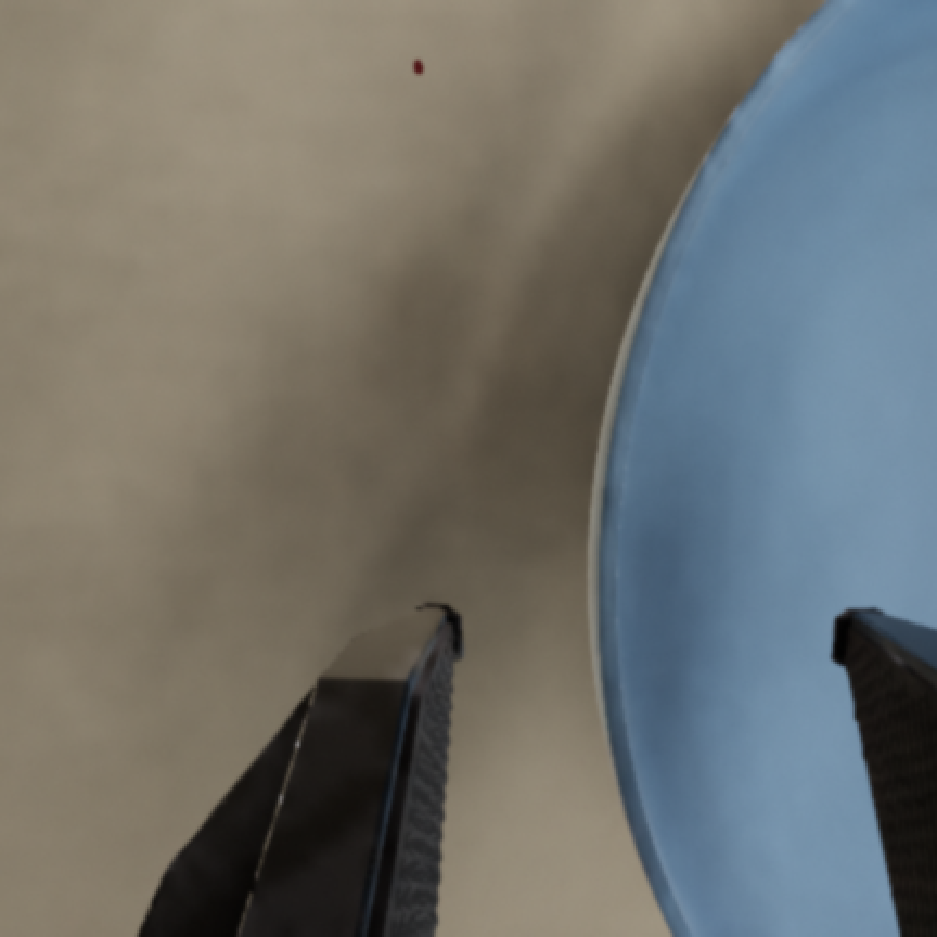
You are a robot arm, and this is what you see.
Question: Which direction and how far sideways to align the fingertips with the point at <794, 651>?
Answer: 0.031m right, more or less.

Question: to point at the point at <560, 254> how must the gripper move in left right and up down
Answer: That's 0.008m left and 0.004m up.

Question: Would you say the point at <786, 645> is left or right of the gripper?
Answer: Should be right.

Question: How far forward along the gripper's pointing direction does the point at <786, 645> sit relative to the gripper's fingertips?
Answer: 0.060m from the fingertips.

